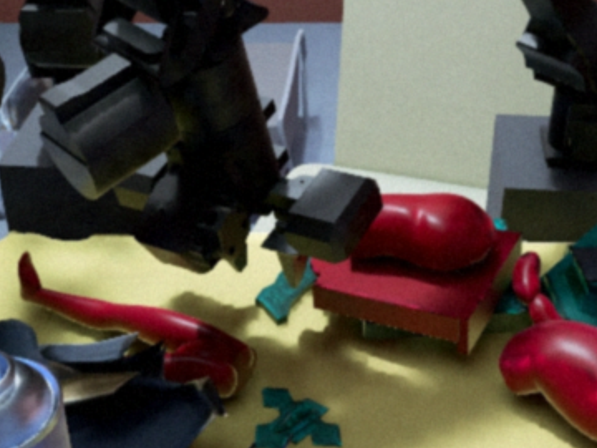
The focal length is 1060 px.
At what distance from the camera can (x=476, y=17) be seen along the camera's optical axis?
145.1 centimetres

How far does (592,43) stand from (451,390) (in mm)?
329

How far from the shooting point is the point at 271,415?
696 mm

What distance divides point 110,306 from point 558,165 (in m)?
0.435

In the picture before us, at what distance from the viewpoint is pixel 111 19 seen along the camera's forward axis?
630 millimetres

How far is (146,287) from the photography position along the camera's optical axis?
81.3cm

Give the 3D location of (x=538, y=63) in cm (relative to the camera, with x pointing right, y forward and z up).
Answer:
(20.6, 91.3, 13.8)

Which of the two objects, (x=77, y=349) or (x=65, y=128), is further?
(x=77, y=349)

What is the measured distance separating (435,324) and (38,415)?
0.323m

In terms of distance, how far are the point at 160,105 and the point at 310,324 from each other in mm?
236

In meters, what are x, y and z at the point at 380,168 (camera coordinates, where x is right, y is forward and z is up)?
(0.122, 1.582, 0.083)

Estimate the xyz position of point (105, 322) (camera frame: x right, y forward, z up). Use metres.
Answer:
(-0.137, 0.755, -0.070)

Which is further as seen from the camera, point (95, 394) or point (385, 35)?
point (385, 35)

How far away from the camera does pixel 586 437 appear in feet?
2.222

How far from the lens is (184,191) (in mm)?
662

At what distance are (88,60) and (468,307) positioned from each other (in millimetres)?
420

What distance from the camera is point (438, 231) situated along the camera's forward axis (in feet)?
2.393

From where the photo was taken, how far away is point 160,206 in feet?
2.179

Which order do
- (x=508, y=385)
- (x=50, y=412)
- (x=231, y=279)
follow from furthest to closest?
(x=231, y=279)
(x=508, y=385)
(x=50, y=412)

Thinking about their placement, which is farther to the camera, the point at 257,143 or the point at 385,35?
the point at 385,35

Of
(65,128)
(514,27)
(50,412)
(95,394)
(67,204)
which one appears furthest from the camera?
(514,27)

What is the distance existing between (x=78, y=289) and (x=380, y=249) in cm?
23.5

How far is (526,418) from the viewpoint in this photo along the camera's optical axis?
691 millimetres
